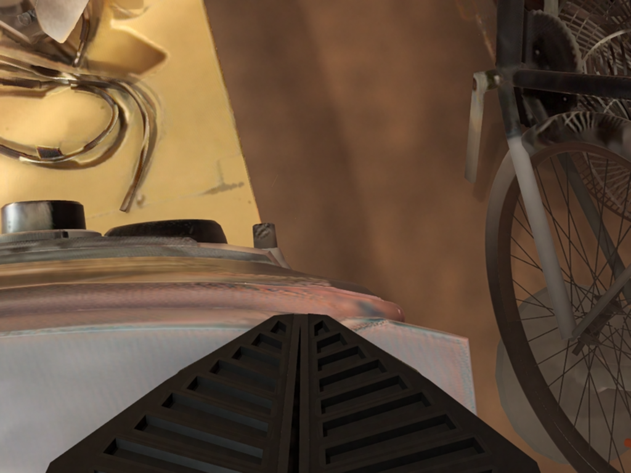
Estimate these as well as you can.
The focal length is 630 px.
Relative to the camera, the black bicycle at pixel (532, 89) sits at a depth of 1.07 metres.
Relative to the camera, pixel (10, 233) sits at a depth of 0.28 metres.
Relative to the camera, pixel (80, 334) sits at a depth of 0.15 metres.
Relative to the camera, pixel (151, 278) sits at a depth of 0.18 metres.
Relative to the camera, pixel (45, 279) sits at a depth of 0.18 metres.
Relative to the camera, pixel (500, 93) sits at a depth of 1.05 metres.
